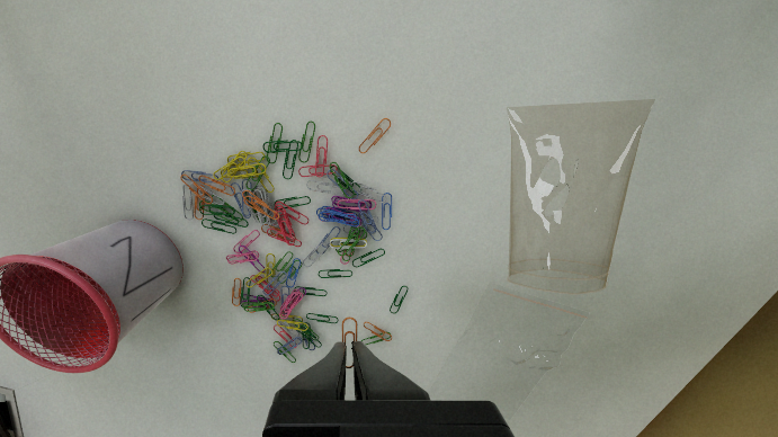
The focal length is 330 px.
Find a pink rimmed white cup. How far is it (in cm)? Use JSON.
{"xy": [128, 269], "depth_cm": 24.2}
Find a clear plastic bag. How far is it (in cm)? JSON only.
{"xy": [588, 169], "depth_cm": 21.4}
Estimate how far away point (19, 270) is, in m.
0.232
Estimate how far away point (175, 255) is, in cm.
29.2
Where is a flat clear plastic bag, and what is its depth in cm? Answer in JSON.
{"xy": [504, 355], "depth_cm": 31.0}
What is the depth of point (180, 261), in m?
0.299
